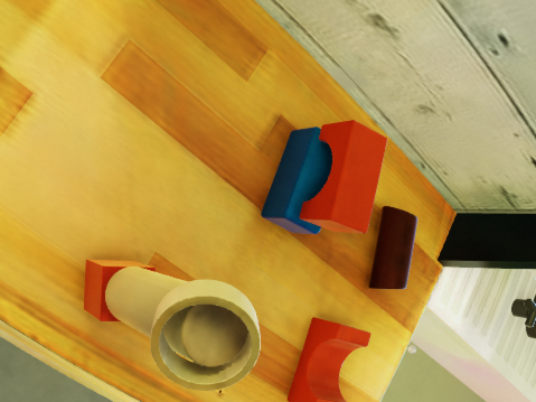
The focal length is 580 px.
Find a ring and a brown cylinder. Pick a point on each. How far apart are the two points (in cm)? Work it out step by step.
Ring: at (171, 366), depth ~ 20.5 cm
Brown cylinder: at (391, 267), depth ~ 38.9 cm
Difference across the image ~ 13.2 cm
Depth difference = 38.9 - 20.5 = 18.4 cm
Total distance = sqrt(difference across the image**2 + depth difference**2) = sqrt(13.2**2 + 18.4**2) = 22.6 cm
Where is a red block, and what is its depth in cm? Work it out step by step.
Location: (349, 199)
Edge pixels: (331, 230), (358, 122)
Apparent size = sqrt((358 - 331)**2 + (230 - 122)**2) = 111 px
Actual size ~ 6.6 cm
Distance = focal length * actual size / apparent size = 580 * 6.6 / 111 = 34.5 cm
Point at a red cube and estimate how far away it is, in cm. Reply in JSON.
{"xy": [97, 278], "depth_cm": 28.4}
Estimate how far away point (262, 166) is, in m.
0.37
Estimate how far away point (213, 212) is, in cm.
34.7
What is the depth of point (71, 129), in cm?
30.5
